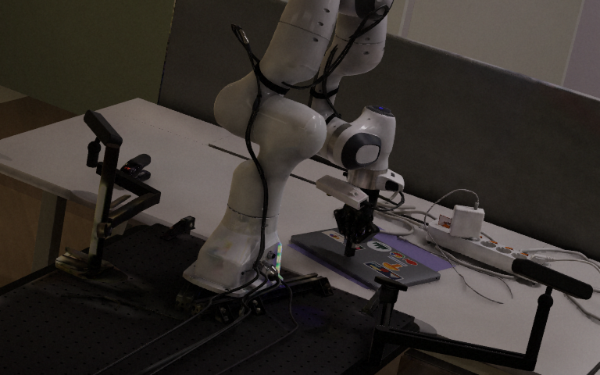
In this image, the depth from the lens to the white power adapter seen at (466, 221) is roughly 12.8 feet.
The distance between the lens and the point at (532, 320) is 11.9 feet.
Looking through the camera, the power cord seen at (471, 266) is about 12.7 feet away.
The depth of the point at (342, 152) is 11.6 feet.
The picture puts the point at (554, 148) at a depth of 13.4 feet.
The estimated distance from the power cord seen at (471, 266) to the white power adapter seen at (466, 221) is 0.4 feet.
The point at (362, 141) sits 11.6 feet from the camera.
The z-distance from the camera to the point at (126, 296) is 10.7 feet.
